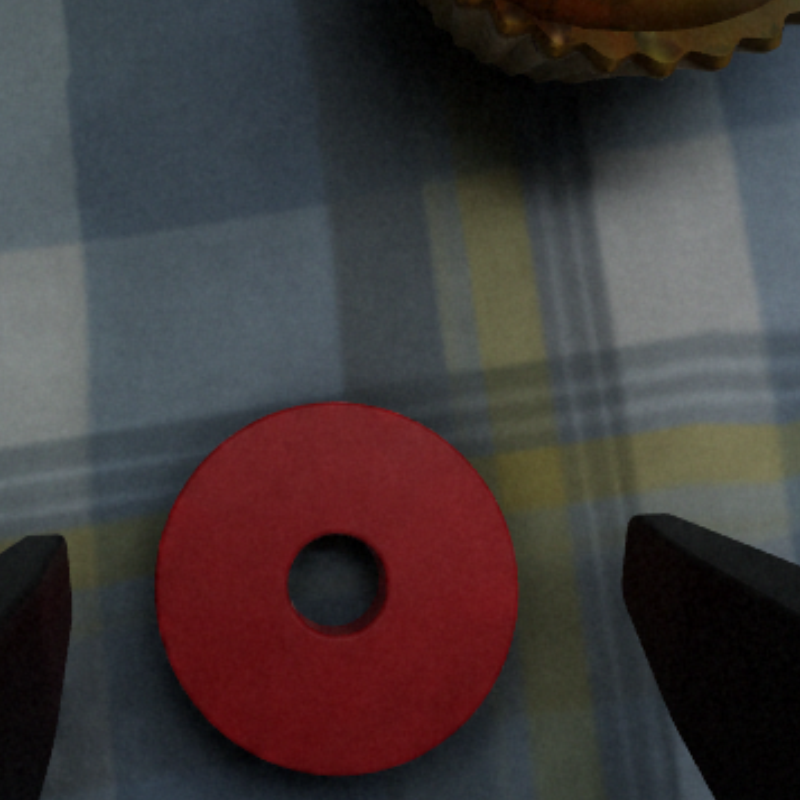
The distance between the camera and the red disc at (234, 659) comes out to 0.117 metres.
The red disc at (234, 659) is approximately 0.043 metres in width.
